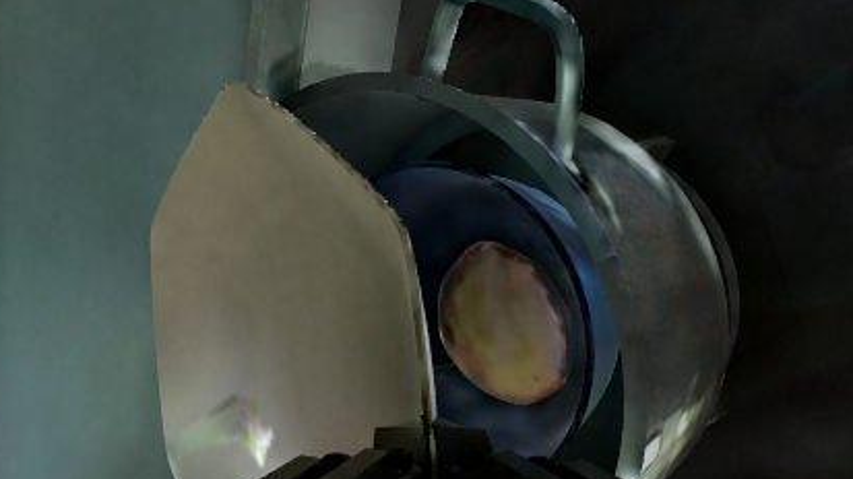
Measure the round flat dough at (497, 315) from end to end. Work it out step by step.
Physical size: about 8.9 cm
Opposite edges: (450, 268), (563, 381)
Size in the image = sqrt((563 - 450)^2 + (381 - 268)^2) = 160 px
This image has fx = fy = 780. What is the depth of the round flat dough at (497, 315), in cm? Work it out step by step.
Distance from the camera = focal length * physical size / size in the image = 780 * 8.9 / 160 = 43.4 cm
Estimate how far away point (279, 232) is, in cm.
32.0
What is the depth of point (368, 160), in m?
0.478
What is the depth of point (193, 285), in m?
0.366
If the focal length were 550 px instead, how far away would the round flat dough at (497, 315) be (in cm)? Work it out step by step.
Distance from the camera = focal length * physical size / size in the image = 550 * 8.9 / 160 = 30.6 cm
